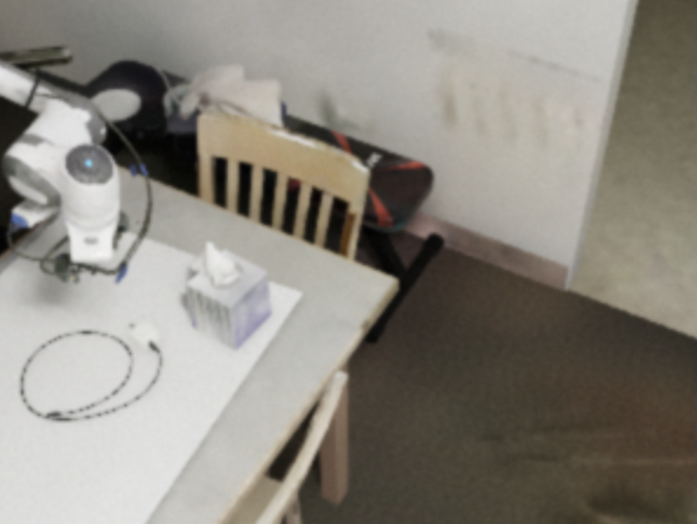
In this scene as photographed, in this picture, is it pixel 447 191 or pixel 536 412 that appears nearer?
pixel 536 412

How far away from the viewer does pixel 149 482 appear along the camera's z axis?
1.877 metres

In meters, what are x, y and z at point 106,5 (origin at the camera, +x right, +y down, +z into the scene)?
(-0.777, -0.832, 3.442)

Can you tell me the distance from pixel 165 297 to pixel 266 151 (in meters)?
0.422

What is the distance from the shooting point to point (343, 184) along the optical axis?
7.580 ft

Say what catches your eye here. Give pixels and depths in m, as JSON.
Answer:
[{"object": "tissue box", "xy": [245, 306], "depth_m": 2.036}]

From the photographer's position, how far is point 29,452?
6.324 ft

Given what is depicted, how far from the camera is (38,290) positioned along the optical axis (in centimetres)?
219.5

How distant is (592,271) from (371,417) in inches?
35.52

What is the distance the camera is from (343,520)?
2.674m

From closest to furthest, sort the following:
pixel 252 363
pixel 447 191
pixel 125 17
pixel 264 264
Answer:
pixel 252 363, pixel 264 264, pixel 447 191, pixel 125 17

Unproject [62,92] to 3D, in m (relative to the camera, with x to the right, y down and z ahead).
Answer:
(-0.454, -0.272, 1.714)

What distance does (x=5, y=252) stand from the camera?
7.488 feet

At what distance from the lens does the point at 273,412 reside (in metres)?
1.983

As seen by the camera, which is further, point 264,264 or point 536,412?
point 536,412

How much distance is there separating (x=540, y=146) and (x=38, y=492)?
1.647 metres

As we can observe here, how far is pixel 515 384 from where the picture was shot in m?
2.963

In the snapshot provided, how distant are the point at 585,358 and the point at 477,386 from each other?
1.131 feet
